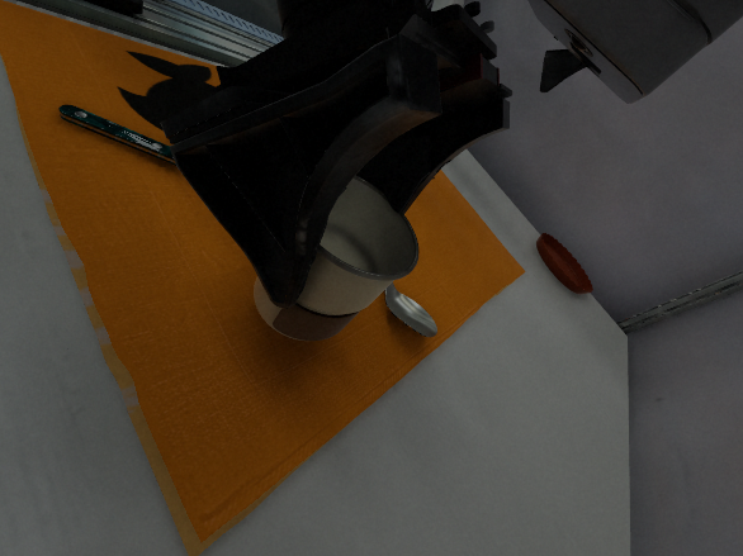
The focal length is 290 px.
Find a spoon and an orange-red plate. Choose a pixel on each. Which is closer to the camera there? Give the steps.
Spoon: at (416, 313), depth ≈ 29.3 cm
Orange-red plate: at (561, 265), depth ≈ 72.7 cm
Compare the depths: 29.3 < 72.7
Closer to the camera: spoon
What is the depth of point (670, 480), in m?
0.35
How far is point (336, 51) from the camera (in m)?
0.09
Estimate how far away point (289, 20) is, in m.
0.10
